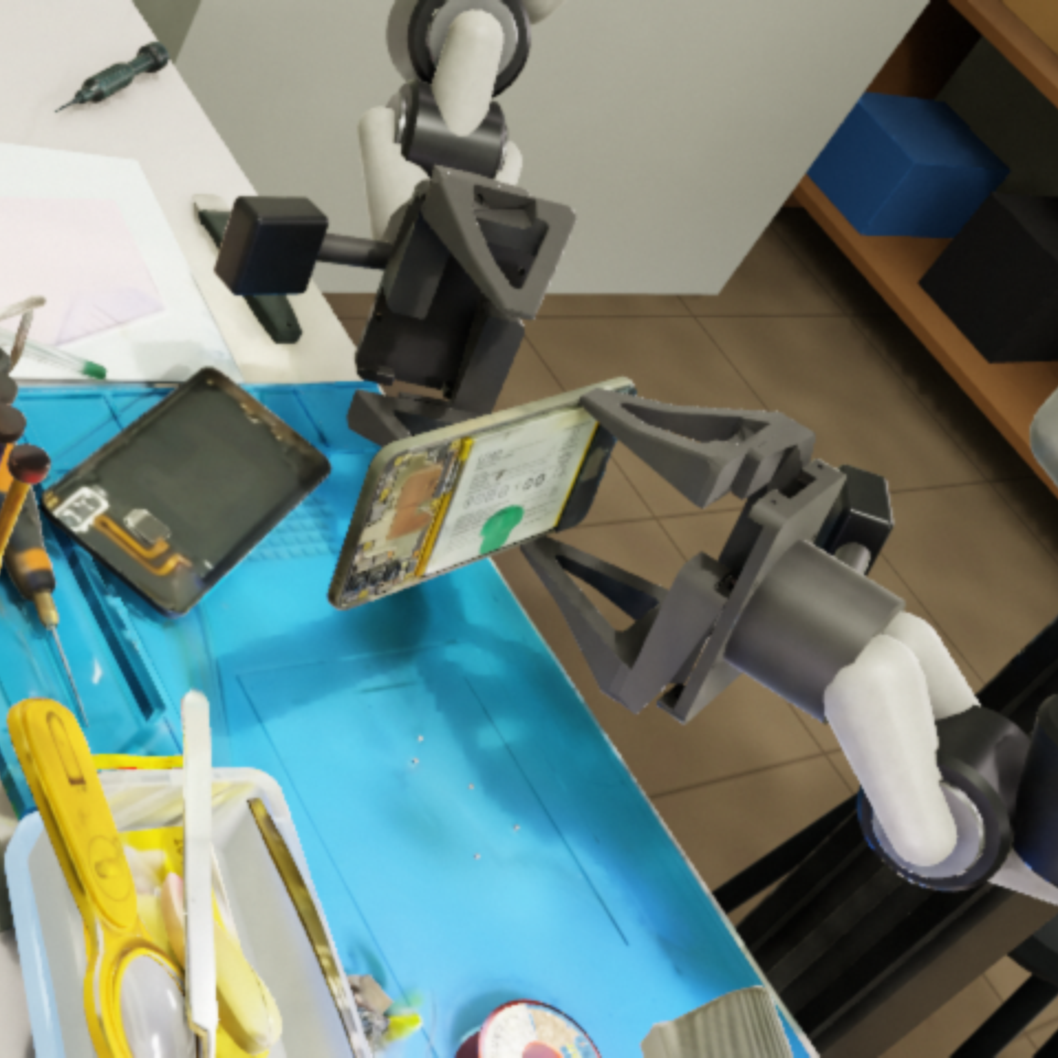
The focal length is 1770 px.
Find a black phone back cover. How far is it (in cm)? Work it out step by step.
Location: (234, 450)
Endpoints: (126, 425), (248, 551)
Apparent size = sqrt((248 - 126)^2 + (551 - 425)^2) = 175 px
Physical size: about 8.5 cm
Distance from the camera = focal length * physical size / apparent size = 1770 * 8.5 / 175 = 86.0 cm
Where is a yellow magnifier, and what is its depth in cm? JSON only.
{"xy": [45, 735], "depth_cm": 61.5}
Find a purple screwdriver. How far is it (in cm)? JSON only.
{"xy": [3, 417], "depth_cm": 64.8}
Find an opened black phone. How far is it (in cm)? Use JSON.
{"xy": [400, 543], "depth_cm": 66.9}
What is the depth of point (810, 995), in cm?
113.9
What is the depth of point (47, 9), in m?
1.096
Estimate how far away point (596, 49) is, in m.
2.188
